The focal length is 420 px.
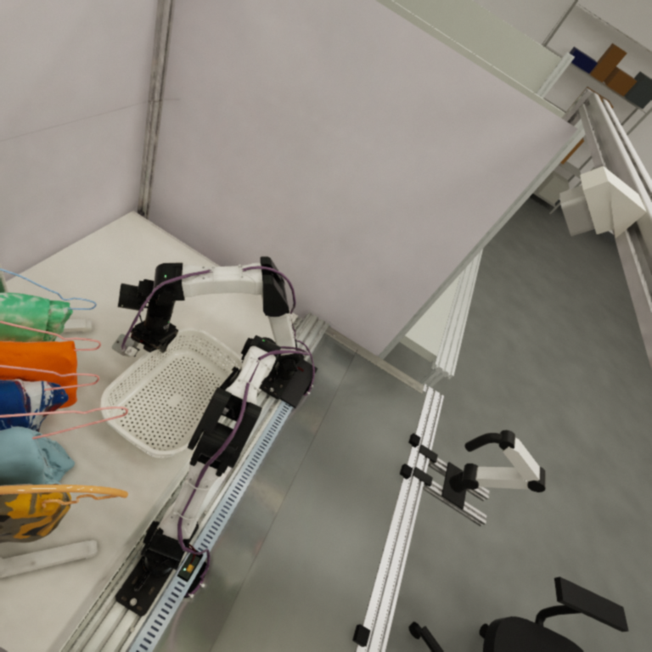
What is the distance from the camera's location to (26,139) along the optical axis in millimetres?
968

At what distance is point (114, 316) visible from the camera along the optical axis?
1.234 m

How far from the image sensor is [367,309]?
1466 mm

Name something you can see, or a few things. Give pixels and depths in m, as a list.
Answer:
- orange hanger [46, 488]: 0.611 m
- white plastic basket [138, 389]: 1.094 m

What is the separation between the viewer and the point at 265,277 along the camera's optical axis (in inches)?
37.63

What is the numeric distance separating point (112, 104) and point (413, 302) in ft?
3.450

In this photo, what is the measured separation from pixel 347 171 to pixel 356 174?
2.6 cm

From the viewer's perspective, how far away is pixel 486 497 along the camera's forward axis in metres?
1.383

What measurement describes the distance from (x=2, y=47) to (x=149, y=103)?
48.3 centimetres

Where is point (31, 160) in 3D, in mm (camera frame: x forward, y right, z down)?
(1014, -718, -403)

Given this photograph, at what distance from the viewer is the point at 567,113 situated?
93.8 centimetres

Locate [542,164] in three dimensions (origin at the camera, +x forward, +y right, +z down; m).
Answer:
(1.000, 0.520, -0.389)

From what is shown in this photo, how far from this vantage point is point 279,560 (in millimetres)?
1005

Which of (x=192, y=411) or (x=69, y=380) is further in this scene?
(x=192, y=411)

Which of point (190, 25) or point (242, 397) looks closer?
point (242, 397)

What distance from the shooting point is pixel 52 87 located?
94.7cm

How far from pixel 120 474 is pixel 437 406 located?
3.498 ft

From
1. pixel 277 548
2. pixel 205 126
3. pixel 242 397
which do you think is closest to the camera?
pixel 242 397
